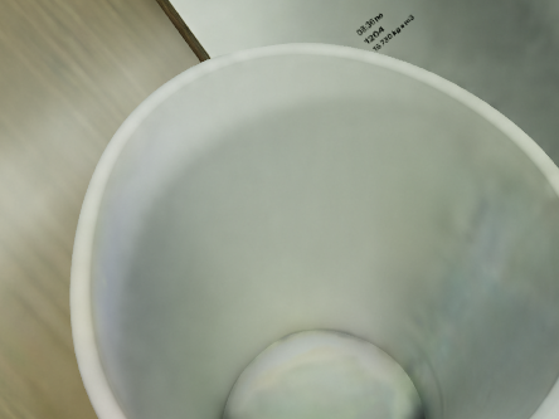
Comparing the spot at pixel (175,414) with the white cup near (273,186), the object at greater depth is the white cup near (273,186).
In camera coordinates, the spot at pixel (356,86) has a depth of 13.2cm.
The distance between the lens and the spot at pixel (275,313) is 19.1cm.
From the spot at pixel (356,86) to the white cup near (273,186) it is 3.6cm.
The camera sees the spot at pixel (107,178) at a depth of 11.3cm.
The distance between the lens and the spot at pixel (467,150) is 12.4cm.
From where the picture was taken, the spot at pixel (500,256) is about 12.8cm away.
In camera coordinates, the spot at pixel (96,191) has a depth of 11.0cm.
